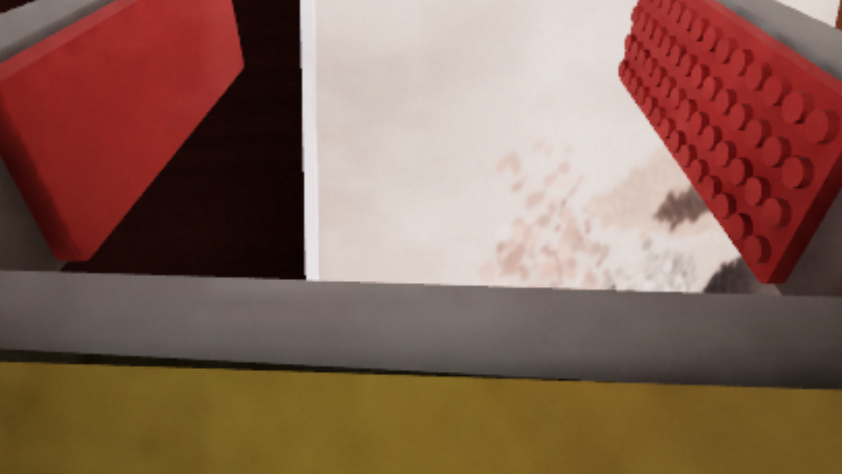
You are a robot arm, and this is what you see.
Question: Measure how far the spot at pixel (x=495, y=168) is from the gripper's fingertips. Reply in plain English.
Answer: The Euclidean distance from the gripper fingertips to the spot at pixel (x=495, y=168) is 5.2cm.

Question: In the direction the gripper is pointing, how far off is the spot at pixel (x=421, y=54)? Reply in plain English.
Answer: Along where the gripper points, the separation between its tips and the spot at pixel (x=421, y=54) is 1.4cm.

